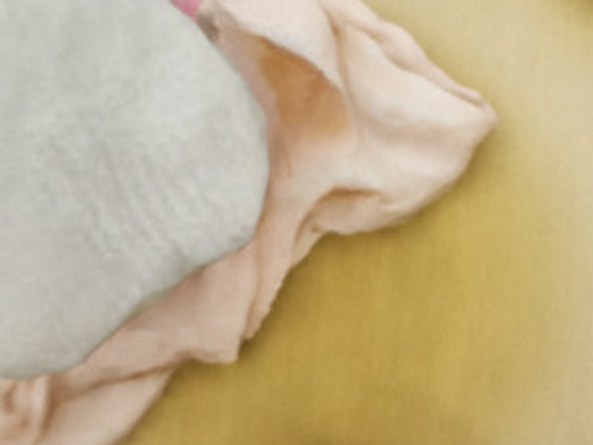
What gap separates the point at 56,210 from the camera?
0.12 meters

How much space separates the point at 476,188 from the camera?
0.714 feet

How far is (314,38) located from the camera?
155 mm

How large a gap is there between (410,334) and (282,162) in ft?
0.26

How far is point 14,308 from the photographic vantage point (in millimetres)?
113

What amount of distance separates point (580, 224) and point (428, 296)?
2.70 inches

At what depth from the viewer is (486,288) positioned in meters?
0.21

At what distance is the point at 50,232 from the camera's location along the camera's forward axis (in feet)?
0.38

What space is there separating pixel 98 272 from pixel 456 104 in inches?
5.34

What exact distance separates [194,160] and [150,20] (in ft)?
0.11

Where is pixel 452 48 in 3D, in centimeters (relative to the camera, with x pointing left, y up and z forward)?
(-6.7, 7.4, 23.6)

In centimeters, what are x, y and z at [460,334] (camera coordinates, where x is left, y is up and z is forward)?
(-5.9, -4.1, 20.3)

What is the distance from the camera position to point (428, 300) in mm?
207

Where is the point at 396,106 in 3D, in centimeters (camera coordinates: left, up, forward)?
(-3.5, 4.0, 19.7)

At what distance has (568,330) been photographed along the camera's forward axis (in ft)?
0.66

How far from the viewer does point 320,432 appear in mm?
197
